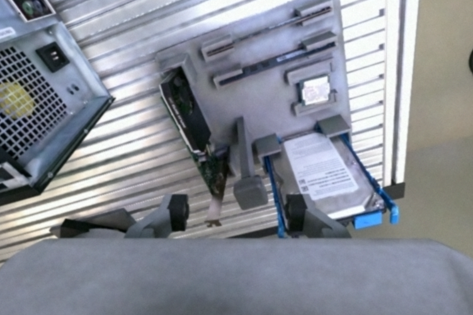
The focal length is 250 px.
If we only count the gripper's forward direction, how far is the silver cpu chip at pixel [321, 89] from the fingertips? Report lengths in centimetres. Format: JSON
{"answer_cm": 17.9}
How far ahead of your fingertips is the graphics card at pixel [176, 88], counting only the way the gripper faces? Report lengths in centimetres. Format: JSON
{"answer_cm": 12.9}
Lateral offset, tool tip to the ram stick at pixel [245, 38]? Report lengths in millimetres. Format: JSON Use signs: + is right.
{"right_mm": 10}
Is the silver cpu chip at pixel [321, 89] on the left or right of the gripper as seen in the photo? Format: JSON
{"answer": "right"}
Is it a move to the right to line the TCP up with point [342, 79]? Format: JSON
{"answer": true}
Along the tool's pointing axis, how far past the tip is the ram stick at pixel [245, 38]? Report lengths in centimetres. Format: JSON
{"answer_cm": 15.5}
